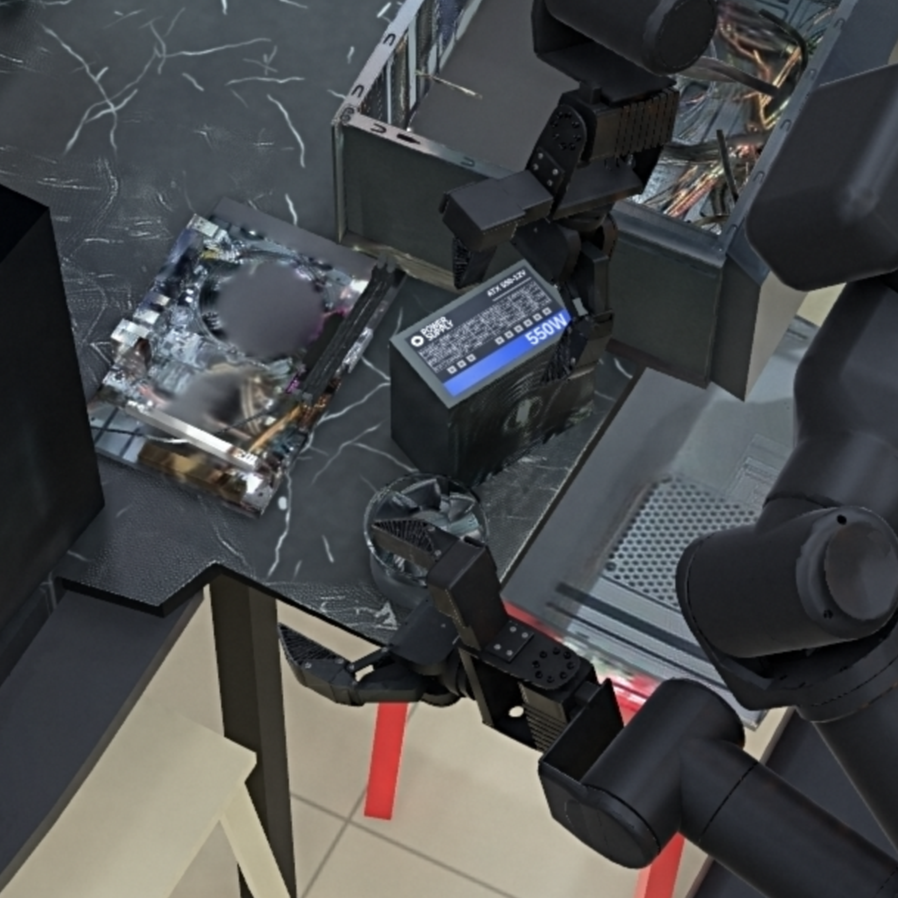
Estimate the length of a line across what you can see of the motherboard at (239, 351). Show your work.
Actual span ≈ 17.9 cm
Opposite edges: (146, 295), (328, 405)
Span in the image = sqrt((328 - 146)^2 + (405 - 295)^2) = 213 px
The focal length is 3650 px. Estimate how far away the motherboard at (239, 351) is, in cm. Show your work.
Depth = focal length * actual span / span in the image = 3650 * 17.9 / 213 = 306.7 cm
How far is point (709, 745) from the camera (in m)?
2.54
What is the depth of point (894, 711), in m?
2.36
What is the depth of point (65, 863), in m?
3.22
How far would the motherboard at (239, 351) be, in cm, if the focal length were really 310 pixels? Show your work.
Depth = focal length * actual span / span in the image = 310 * 17.9 / 213 = 26.1 cm
